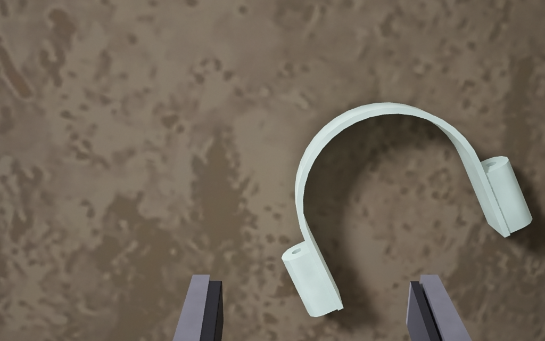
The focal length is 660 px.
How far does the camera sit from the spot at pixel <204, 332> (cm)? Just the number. 13.7
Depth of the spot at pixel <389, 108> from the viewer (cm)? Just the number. 31.1
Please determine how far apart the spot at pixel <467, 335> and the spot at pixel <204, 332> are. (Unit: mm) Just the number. 54
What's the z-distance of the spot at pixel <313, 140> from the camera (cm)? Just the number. 33.3
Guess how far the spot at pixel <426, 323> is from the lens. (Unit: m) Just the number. 0.140
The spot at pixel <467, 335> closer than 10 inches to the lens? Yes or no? yes
